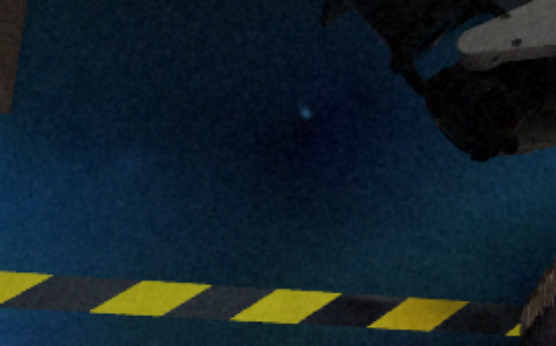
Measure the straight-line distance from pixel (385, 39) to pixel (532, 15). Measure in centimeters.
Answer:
9.7
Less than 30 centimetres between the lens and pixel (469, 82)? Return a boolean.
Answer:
False
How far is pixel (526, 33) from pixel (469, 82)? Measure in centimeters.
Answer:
4.6
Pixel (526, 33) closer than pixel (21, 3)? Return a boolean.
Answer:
True
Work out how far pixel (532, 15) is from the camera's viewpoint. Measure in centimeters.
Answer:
49.7
